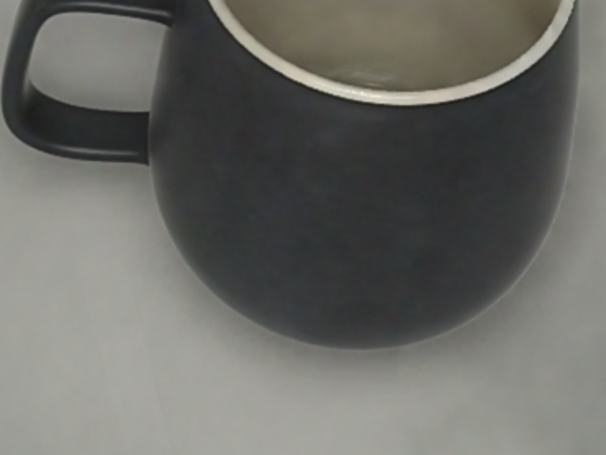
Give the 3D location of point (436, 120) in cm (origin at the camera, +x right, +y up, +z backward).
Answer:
(2.6, 2.1, -56.6)

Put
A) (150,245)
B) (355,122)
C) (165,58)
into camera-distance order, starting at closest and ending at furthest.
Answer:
1. (355,122)
2. (165,58)
3. (150,245)

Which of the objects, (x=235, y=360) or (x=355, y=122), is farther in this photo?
(x=235, y=360)

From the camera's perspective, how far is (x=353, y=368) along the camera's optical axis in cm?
63.0

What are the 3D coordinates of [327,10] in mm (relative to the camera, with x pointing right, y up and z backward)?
(6, 50, -661)

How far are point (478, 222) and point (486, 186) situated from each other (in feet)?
0.033

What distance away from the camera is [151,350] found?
62.9 cm

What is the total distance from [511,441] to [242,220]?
8.0cm

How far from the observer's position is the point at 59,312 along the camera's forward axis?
63.3cm

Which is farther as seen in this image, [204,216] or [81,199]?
[81,199]

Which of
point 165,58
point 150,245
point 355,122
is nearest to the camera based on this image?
point 355,122

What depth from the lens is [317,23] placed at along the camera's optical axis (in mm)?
663

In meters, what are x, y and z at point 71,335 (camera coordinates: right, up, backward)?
(-0.051, -0.024, -0.629)

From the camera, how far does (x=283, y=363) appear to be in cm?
62.9

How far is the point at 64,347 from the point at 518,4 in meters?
0.125

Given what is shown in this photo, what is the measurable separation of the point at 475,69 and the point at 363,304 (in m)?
0.083

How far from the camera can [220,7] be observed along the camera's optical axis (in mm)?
572

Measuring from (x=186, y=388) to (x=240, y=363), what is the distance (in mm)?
14

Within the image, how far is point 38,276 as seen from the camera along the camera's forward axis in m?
0.638

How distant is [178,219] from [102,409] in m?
0.044

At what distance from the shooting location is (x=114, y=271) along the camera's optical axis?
64.1cm

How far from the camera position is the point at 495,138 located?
1.891 ft
